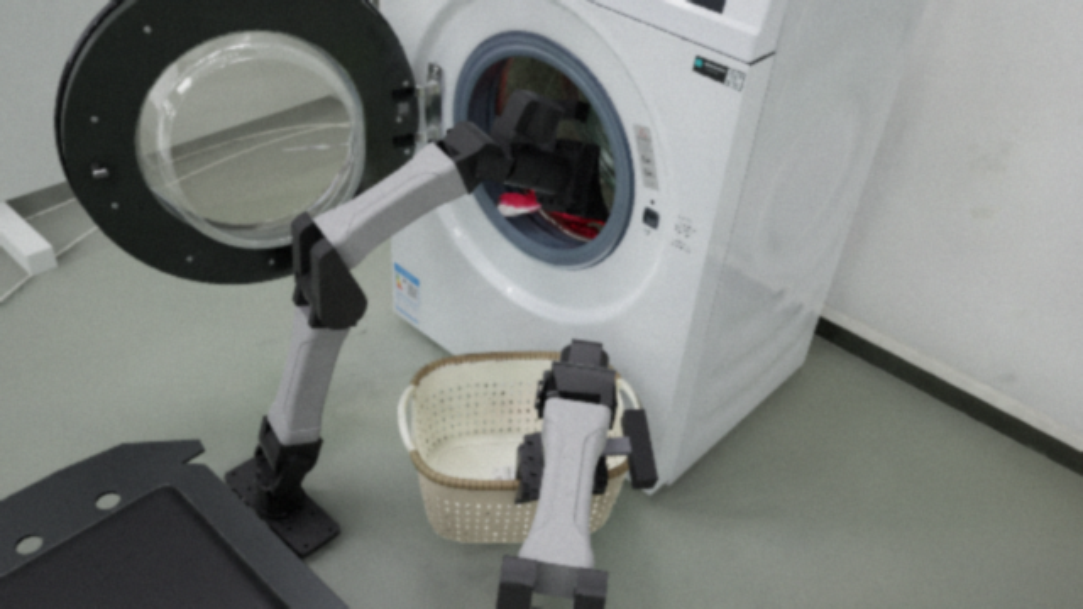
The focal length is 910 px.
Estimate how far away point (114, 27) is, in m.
1.080
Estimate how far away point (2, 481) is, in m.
1.341
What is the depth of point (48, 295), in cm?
167.8
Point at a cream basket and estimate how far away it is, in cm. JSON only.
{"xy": [467, 464], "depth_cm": 130.9}
